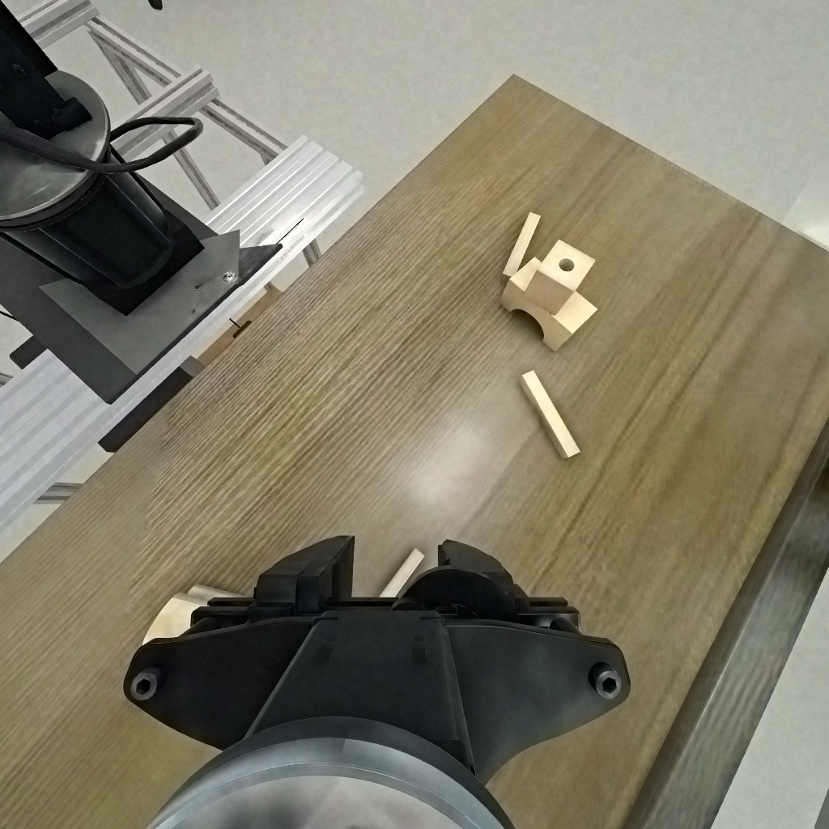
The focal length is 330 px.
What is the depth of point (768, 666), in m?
0.213
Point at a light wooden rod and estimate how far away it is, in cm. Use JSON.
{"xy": [412, 565], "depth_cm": 21.7}
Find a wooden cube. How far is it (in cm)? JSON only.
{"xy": [550, 294], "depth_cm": 22.5}
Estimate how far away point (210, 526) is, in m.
0.229
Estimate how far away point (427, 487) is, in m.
0.238
